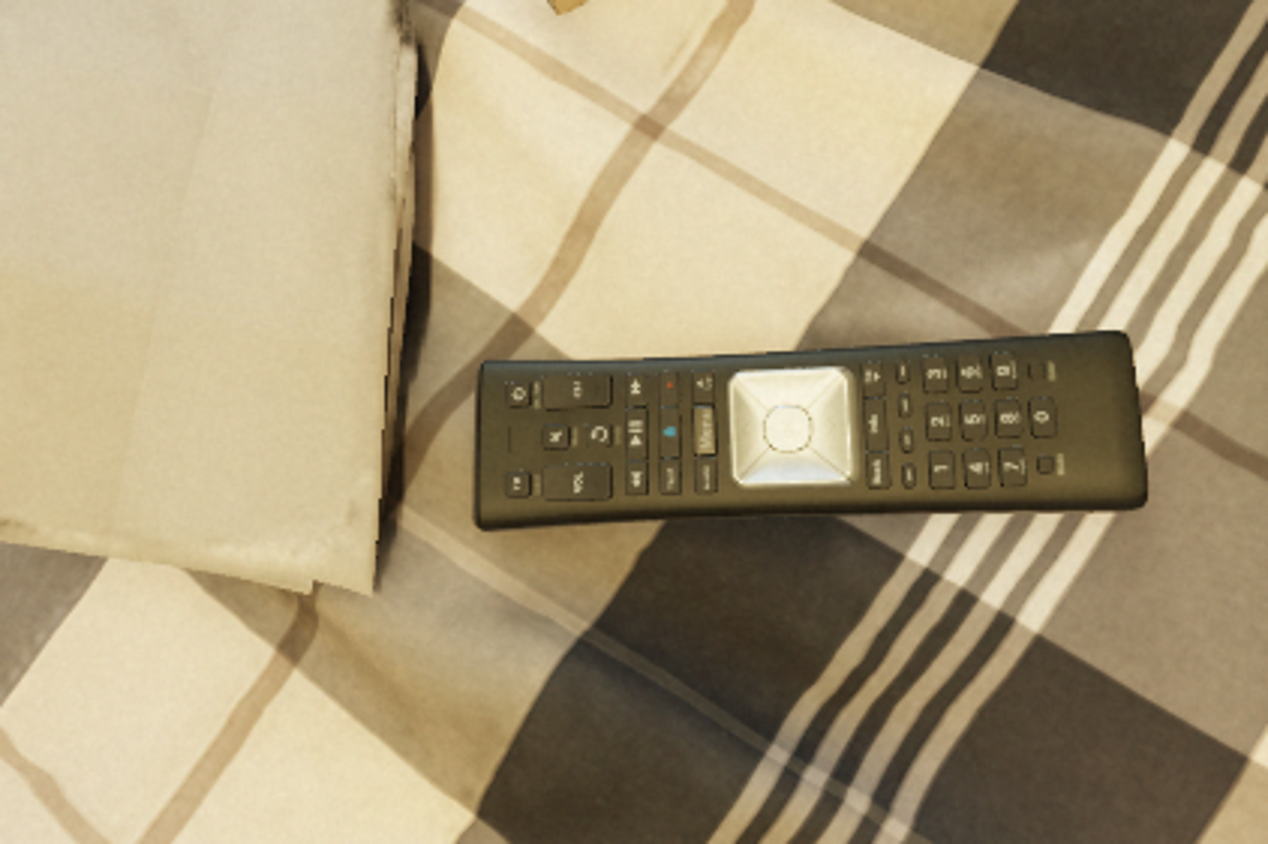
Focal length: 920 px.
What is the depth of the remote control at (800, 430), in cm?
25.1
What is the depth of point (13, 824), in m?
0.294
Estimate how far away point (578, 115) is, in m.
0.298
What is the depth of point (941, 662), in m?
0.266
